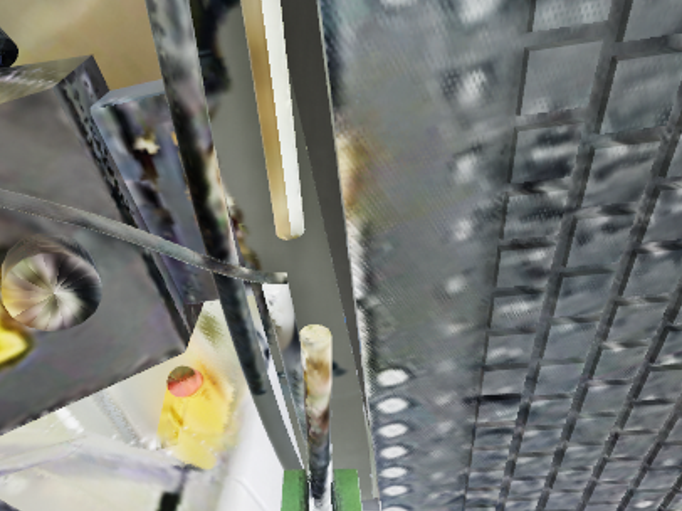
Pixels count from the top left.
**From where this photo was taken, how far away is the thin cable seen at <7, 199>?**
0.10 meters

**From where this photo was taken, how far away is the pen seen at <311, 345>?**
0.10 meters

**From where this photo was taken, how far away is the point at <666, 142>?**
0.12 meters

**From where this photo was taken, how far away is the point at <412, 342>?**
0.15 meters

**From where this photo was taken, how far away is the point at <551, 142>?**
0.12 meters

